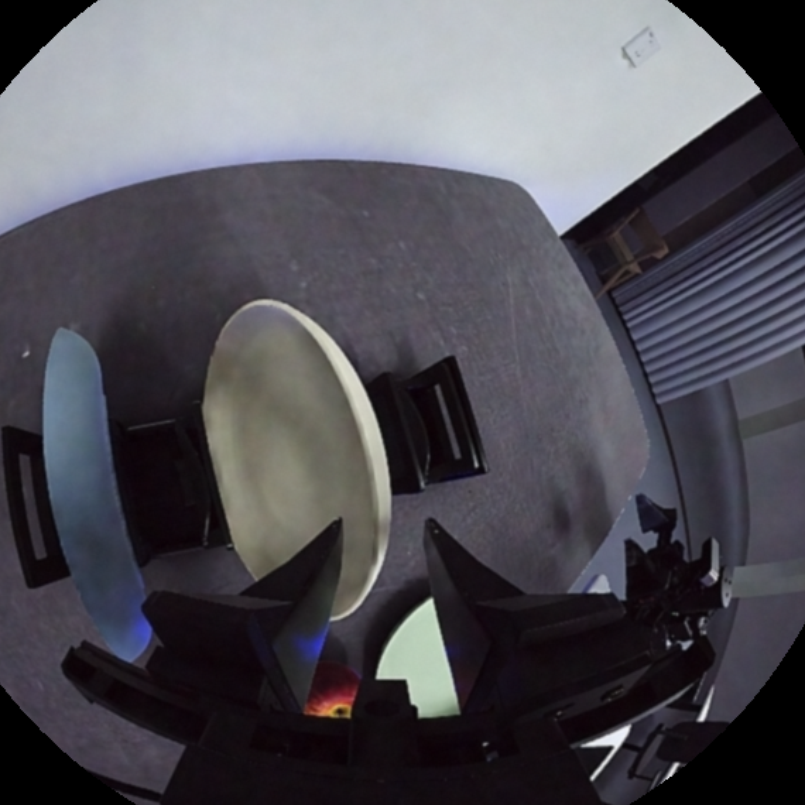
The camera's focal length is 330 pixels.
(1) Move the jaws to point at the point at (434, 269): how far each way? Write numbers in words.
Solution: right: seventy-three millimetres / up: one hundred forty-six millimetres
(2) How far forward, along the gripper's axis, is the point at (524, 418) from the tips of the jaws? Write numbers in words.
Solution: three hundred seven millimetres
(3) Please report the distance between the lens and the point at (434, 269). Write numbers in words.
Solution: four hundred forty-four millimetres
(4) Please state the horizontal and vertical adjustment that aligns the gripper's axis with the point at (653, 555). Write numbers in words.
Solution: right: three hundred seventy millimetres / down: two hundred eight millimetres
